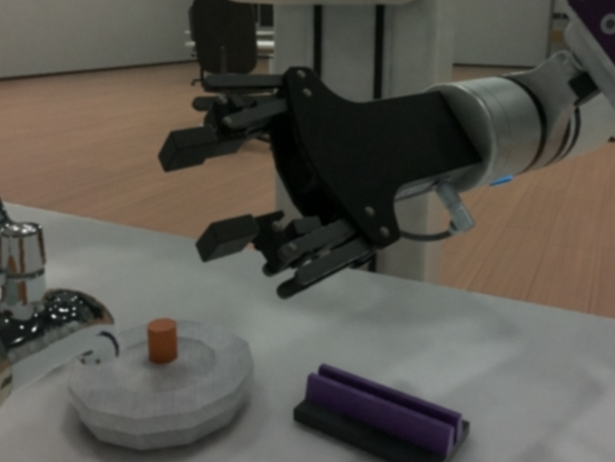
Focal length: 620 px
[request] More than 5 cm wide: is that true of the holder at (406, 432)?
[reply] nope
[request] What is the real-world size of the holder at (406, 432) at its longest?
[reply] 8.6 cm
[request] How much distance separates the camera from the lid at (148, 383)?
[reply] 33.6 cm
